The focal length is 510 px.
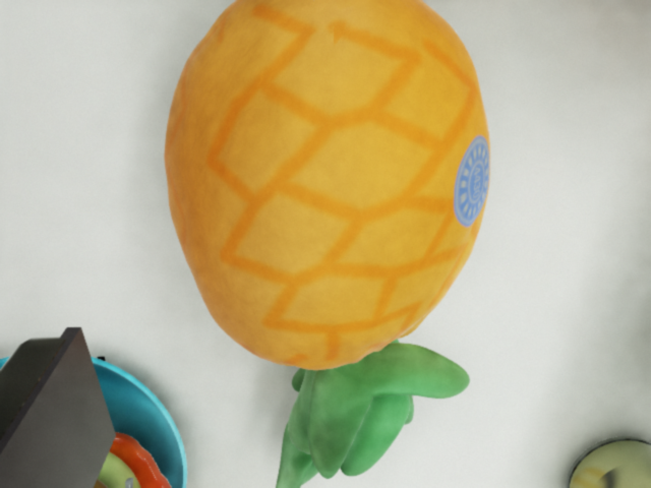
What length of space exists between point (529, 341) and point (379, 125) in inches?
5.43

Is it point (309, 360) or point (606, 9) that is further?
point (606, 9)

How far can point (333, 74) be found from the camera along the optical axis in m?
0.097

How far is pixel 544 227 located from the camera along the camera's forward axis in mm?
189

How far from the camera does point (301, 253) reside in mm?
102

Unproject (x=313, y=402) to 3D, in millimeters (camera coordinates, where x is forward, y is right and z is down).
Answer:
(147, -3, 46)

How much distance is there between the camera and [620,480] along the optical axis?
19.2 centimetres

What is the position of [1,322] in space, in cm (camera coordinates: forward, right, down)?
(19.5, -12.4, 3.0)

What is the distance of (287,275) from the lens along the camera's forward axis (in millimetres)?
105

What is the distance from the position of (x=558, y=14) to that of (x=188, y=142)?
135 millimetres

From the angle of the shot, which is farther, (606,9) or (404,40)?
(606,9)

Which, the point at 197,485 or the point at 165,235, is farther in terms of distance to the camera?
the point at 197,485

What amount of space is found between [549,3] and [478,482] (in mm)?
188

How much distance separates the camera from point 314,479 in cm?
21.4

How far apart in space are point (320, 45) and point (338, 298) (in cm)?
5.1

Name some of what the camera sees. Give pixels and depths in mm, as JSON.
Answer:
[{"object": "pineapple plush", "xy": [335, 231], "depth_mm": 100}]

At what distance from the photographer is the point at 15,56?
171 mm

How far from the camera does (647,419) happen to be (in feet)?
0.688
